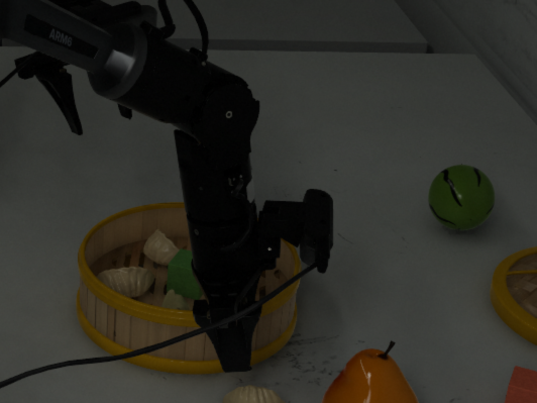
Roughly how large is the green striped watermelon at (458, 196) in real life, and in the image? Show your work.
Physical size ≈ 7.4 cm
Opposite edges: (427, 196), (494, 196)
Size in the image = 494 - 427 = 67 px
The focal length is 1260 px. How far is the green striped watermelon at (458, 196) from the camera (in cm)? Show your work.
Depth = focal length * physical size / size in the image = 1260 * 7.4 / 67 = 139.2 cm
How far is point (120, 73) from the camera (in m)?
0.890
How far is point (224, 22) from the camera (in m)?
2.009
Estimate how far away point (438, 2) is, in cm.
217.2
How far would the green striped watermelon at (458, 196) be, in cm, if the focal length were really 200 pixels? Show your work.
Depth = focal length * physical size / size in the image = 200 * 7.4 / 67 = 22.1 cm
